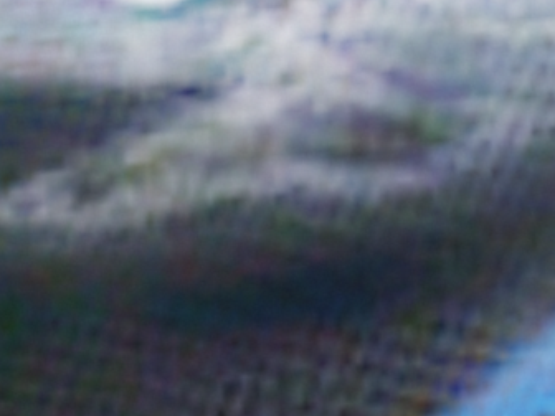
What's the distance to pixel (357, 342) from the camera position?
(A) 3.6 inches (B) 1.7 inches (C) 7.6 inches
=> A
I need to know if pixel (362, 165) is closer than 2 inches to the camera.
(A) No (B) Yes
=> A
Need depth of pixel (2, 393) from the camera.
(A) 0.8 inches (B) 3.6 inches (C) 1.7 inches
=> B
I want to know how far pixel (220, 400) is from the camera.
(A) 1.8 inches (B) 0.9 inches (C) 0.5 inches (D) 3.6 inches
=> D
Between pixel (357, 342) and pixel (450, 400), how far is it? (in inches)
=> 0.3 inches
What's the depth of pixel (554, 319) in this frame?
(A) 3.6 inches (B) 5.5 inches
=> A
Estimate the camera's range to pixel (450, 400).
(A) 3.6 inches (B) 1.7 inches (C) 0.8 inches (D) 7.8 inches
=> A
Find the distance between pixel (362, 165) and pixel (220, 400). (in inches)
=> 0.9 inches
